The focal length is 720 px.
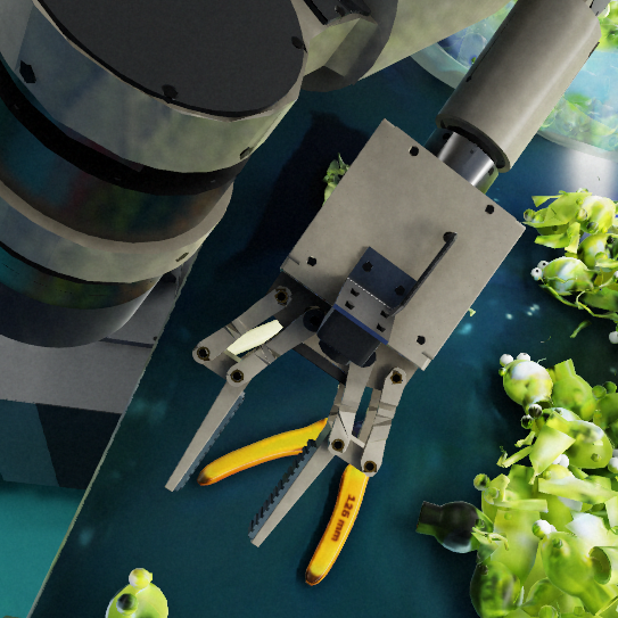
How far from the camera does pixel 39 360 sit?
1.019 m

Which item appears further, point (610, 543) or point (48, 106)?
point (610, 543)

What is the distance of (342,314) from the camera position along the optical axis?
29.4 cm

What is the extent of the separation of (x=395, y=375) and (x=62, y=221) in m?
0.176

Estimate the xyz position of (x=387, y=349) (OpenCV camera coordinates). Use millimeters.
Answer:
(37, 20, 335)

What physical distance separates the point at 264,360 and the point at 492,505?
0.641ft

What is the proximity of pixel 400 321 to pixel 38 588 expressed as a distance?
99.3 centimetres

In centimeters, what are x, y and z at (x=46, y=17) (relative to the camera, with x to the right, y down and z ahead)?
(-5.5, -6.0, 16.1)

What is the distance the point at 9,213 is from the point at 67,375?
0.854 m

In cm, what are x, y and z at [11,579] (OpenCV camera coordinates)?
(-45.8, 42.1, 110.0)

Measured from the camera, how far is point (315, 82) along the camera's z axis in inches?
9.91

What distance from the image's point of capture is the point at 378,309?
314mm

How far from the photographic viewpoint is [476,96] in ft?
1.079

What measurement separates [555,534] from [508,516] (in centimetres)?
3.9

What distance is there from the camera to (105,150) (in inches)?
7.19

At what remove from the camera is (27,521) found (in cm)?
116.5

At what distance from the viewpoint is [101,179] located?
0.620 feet

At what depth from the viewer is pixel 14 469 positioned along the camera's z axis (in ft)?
3.652

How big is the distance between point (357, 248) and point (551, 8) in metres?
0.136
